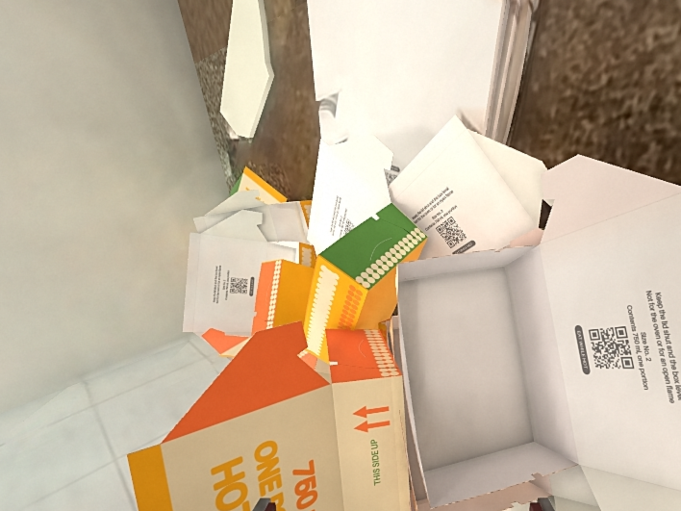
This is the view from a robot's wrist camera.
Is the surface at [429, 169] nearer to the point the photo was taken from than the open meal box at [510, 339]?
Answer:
No
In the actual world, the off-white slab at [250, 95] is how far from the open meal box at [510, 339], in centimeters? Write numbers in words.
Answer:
Sixty-six centimetres
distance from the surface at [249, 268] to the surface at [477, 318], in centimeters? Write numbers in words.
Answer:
Fifty centimetres
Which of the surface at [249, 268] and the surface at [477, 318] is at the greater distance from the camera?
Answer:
The surface at [249, 268]
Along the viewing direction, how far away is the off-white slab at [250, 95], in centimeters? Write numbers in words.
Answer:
Seventy-seven centimetres
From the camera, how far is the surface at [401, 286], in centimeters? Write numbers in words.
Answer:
Thirty-two centimetres
